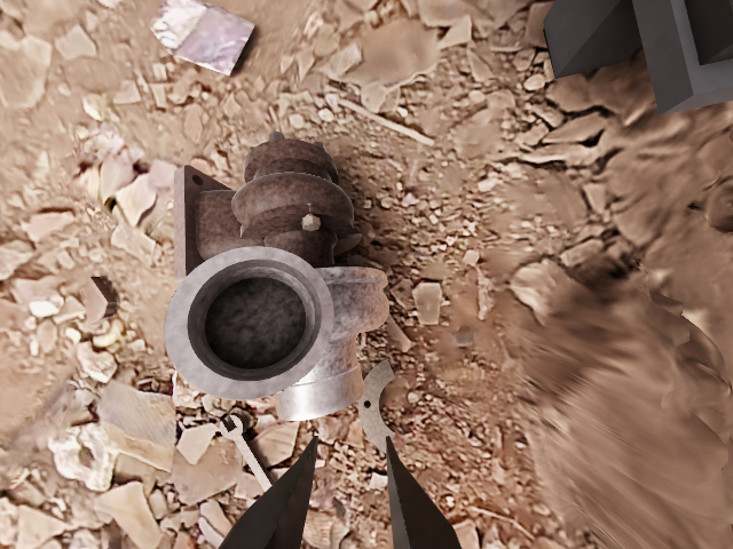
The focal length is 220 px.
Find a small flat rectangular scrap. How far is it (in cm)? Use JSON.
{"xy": [221, 32], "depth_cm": 21.8}
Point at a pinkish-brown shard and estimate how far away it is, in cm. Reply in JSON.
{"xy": [101, 297], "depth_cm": 21.8}
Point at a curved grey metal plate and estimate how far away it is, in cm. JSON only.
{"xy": [378, 436], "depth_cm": 20.3}
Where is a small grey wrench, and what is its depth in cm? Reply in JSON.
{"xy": [242, 439], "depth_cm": 19.9}
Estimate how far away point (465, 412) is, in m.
0.209
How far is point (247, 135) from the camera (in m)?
0.222
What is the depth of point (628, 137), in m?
0.176
